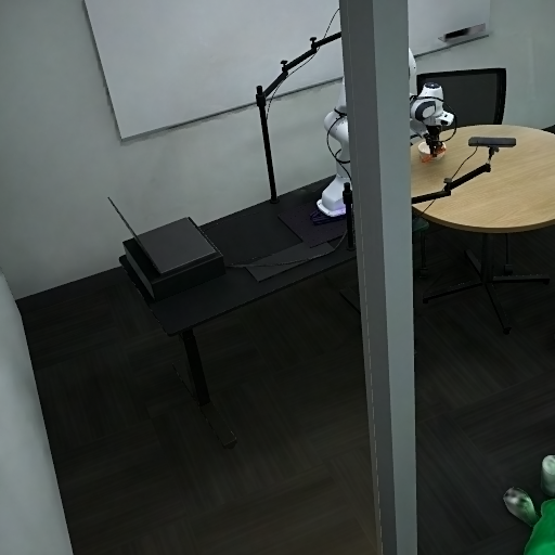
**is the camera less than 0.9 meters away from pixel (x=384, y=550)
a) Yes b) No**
b)

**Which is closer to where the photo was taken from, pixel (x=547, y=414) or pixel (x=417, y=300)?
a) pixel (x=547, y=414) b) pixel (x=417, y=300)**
a)

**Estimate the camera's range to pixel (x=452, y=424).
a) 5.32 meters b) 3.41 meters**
b)

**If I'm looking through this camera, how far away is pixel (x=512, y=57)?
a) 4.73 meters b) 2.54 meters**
a)

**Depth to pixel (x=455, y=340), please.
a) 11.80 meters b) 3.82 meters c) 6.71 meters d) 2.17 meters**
b)

